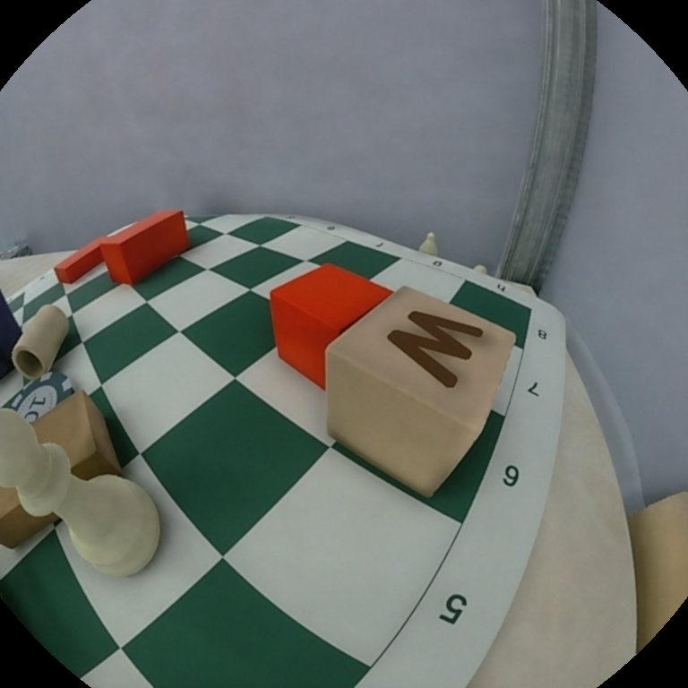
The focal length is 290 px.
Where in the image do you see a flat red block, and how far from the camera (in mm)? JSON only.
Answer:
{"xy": [81, 263], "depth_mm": 139}

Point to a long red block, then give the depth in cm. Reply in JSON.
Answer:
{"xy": [148, 255], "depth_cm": 13.4}

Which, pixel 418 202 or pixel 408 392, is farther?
pixel 418 202

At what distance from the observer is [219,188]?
21.5 centimetres

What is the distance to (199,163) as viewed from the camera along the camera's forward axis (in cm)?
20.0

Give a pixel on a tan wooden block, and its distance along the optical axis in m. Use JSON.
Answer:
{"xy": [412, 369], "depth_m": 0.049}

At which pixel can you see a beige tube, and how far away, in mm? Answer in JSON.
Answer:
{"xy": [54, 321], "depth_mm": 83}

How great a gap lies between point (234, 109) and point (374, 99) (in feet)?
0.357

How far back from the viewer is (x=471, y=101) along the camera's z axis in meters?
0.139

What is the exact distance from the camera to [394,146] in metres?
0.174

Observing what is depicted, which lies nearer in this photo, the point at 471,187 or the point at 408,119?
the point at 408,119

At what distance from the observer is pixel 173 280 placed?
132 mm

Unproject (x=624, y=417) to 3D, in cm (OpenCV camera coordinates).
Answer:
(13.4, 3.5, 9.1)

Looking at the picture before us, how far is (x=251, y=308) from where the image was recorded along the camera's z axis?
4.50 inches

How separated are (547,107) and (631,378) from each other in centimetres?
16.6

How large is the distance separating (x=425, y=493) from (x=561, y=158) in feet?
0.696

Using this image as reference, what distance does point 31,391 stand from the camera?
0.066 meters

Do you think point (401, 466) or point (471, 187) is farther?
point (471, 187)

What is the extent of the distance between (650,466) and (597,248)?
0.122 metres

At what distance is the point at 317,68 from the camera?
14.2cm

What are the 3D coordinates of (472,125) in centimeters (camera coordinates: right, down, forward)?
(8.9, -15.1, 15.1)
